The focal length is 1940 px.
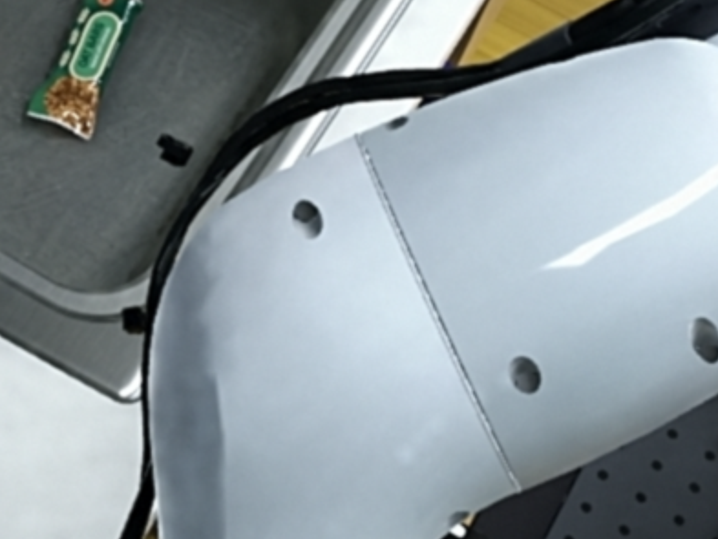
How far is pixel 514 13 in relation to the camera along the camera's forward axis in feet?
8.148

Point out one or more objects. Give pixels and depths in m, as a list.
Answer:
- green snack bar (99, 24): 1.405 m

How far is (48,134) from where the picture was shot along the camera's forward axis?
1.376 metres

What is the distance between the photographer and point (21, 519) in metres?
1.096

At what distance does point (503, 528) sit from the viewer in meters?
1.207

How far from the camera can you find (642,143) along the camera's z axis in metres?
0.513

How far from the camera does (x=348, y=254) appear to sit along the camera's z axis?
0.512 m

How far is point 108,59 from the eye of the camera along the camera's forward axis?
139.4 centimetres

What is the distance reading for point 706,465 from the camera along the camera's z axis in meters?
1.246
